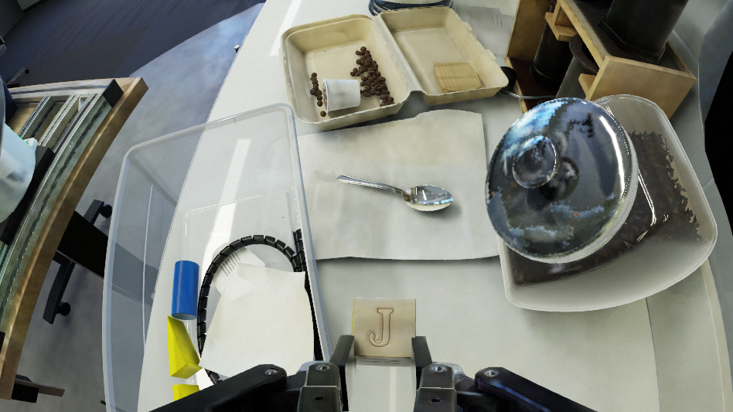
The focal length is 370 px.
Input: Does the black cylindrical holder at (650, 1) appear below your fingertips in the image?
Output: no
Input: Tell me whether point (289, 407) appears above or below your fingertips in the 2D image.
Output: below
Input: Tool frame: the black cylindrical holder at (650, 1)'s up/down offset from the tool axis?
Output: 0.252 meters up
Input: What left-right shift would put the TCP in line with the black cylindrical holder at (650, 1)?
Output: 0.230 meters right
